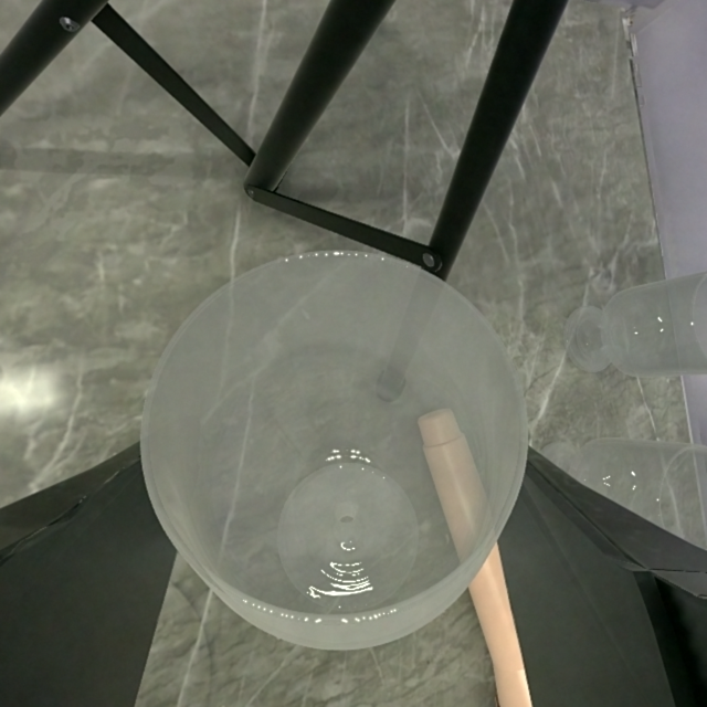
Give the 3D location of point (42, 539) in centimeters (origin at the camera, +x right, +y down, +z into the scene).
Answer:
(-4.6, 2.7, 7.8)

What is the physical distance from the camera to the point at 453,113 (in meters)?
0.412

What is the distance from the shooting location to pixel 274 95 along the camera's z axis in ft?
1.177

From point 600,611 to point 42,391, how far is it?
0.300 metres

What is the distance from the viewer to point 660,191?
548 millimetres

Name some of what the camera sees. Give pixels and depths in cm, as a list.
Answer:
- black music stand (42, 31): 18.6 cm
- clear wine glass (264, 419): 16.4 cm

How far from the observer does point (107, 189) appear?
315 millimetres

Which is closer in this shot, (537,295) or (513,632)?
(513,632)

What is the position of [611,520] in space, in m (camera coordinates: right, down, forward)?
(0.042, 0.027, 0.087)

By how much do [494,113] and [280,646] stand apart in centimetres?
31.8

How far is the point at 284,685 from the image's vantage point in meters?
0.330

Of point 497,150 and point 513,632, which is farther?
point 513,632

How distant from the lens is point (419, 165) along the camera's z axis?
1.302 feet

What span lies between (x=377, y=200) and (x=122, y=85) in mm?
175

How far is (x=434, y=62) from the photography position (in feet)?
1.344

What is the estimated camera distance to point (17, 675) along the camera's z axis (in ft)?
0.242

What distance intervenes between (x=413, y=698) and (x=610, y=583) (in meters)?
0.350

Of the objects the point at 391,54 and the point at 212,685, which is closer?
the point at 212,685
